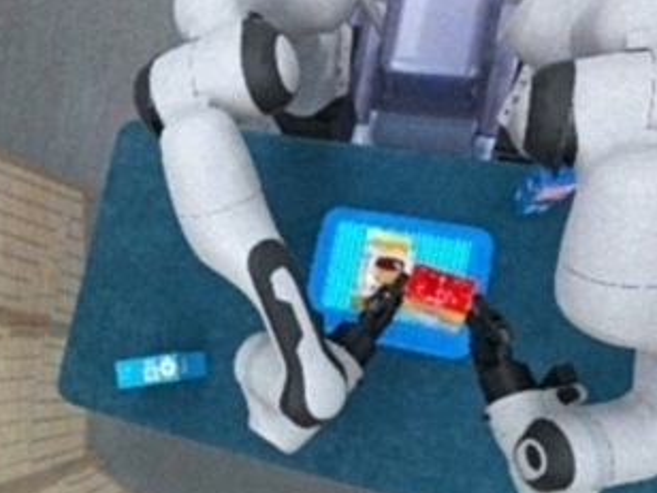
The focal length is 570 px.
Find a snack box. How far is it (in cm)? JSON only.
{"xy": [135, 374], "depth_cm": 116.0}
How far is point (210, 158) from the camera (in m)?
0.649
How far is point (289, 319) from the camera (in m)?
0.691
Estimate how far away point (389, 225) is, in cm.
110.8
